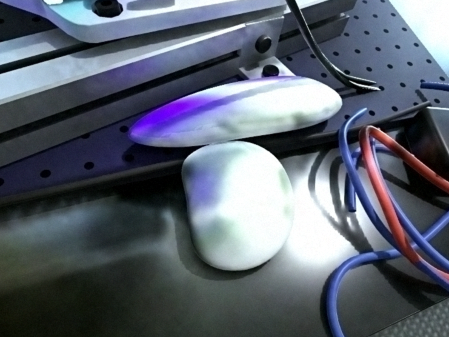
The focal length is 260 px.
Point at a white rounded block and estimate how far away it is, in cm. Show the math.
Position in the image: (236, 219)
Edge pixels: (231, 140), (248, 269)
Size in the image = √((248 - 231)² + (269 - 140)²) = 130 px
Actual size ≈ 8.7 cm
Depth = focal length · actual size / size in the image = 260 · 8.7 / 130 = 17.4 cm
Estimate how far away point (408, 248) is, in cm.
17.3
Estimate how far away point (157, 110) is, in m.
0.170
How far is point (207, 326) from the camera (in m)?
0.158
